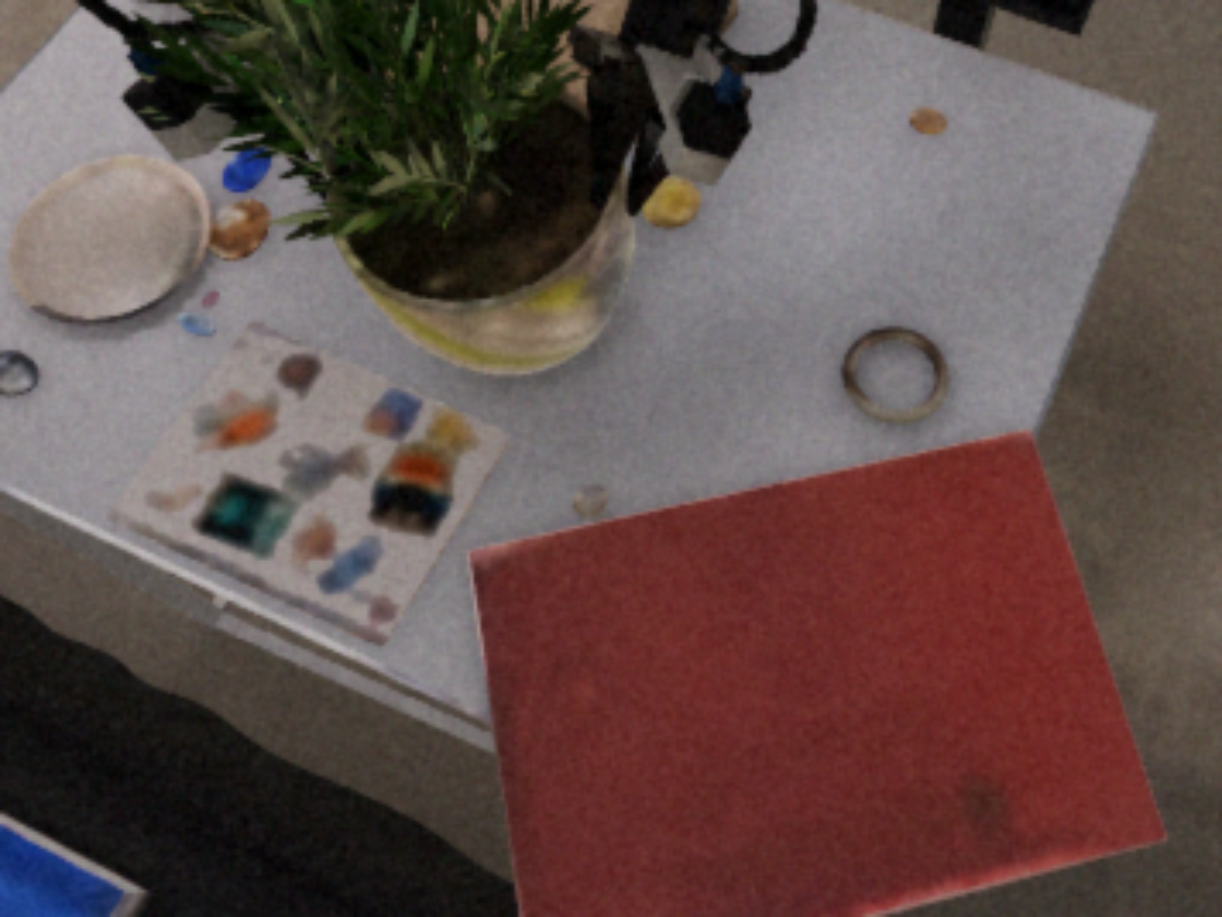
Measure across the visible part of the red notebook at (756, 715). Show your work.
Actual span ≈ 37.4 cm
Edges: (497, 772), (1101, 641)
Apparent span = sqrt((1101 - 497)^2 + (772 - 641)^2) = 618 px
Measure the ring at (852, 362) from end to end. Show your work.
Actual span ≈ 7.4 cm
Edges: (858, 337), (933, 411)
Apparent span = sqrt((933 - 858)^2 + (411 - 337)^2) = 105 px
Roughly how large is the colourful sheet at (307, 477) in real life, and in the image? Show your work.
Actual span ≈ 16.0 cm
Edges: (255, 590), (359, 367)
Apparent span = sqrt((359 - 255)^2 + (590 - 367)^2) = 246 px
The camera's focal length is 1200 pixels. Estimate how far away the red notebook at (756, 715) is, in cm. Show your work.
Distance from the camera = focal length * actual span / apparent span = 1200 * 37.4 / 618 = 72.6 cm
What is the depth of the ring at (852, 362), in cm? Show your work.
Distance from the camera = focal length * actual span / apparent span = 1200 * 7.4 / 105 = 84.6 cm
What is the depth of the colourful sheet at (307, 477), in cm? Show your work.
Distance from the camera = focal length * actual span / apparent span = 1200 * 16.0 / 246 = 78.0 cm
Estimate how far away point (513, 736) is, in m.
0.713
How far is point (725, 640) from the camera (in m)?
0.741
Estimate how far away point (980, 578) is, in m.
0.761
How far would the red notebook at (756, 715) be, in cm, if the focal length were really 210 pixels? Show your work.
Distance from the camera = focal length * actual span / apparent span = 210 * 37.4 / 618 = 12.7 cm
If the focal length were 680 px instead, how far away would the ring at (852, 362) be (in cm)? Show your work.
Distance from the camera = focal length * actual span / apparent span = 680 * 7.4 / 105 = 47.9 cm
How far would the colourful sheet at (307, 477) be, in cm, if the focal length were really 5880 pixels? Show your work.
Distance from the camera = focal length * actual span / apparent span = 5880 * 16.0 / 246 = 382.4 cm
